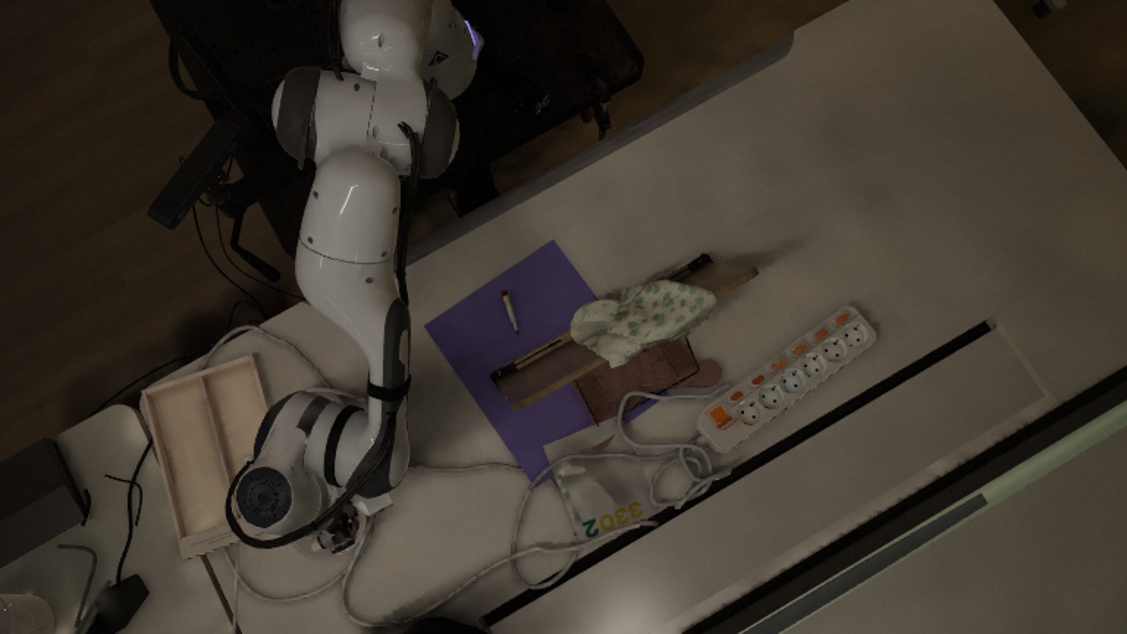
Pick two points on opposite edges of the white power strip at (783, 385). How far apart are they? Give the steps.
Actual size ≈ 7.5 cm
Opposite edges: (766, 362), (795, 402)
Size in the image = √((795 - 766)² + (402 - 362)²) = 49 px
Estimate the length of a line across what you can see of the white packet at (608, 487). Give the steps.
Actual size ≈ 13.0 cm
Opposite edges: (566, 504), (643, 474)
Size in the image = √((643 - 566)² + (504 - 474)²) = 83 px
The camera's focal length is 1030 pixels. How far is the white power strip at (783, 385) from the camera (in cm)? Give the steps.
Distance from the camera = focal length × actual size / size in the image = 1030 × 7.5 / 49 = 157.7 cm
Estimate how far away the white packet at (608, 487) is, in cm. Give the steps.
Distance from the camera = focal length × actual size / size in the image = 1030 × 13.0 / 83 = 161.3 cm
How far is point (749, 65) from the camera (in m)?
1.790
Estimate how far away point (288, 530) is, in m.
1.244
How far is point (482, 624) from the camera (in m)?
1.570
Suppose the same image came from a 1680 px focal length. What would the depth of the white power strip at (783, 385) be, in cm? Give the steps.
Distance from the camera = focal length × actual size / size in the image = 1680 × 7.5 / 49 = 257.1 cm
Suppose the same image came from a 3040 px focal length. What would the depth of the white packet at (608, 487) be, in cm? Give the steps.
Distance from the camera = focal length × actual size / size in the image = 3040 × 13.0 / 83 = 476.1 cm
